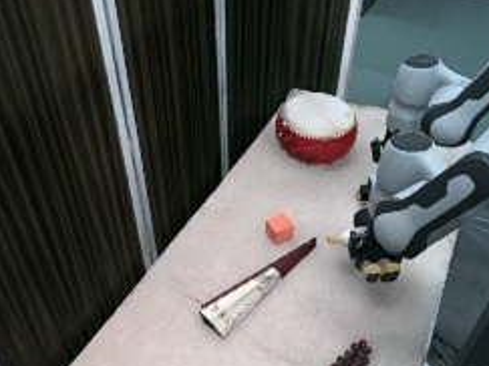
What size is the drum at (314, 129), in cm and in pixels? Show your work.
Real size ≈ 22.9 cm
Edge pixels: (275, 129), (358, 129)
Apparent size = 358 − 275 = 83 px
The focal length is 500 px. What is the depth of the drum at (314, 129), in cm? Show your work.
Distance from the camera = focal length × real size ÷ apparent size = 500 × 22.9 ÷ 83 = 138.0 cm
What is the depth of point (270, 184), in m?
1.358
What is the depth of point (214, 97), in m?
1.720
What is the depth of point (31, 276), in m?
1.169
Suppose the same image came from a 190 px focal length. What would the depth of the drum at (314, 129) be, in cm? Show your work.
Distance from the camera = focal length × real size ÷ apparent size = 190 × 22.9 ÷ 83 = 52.4 cm
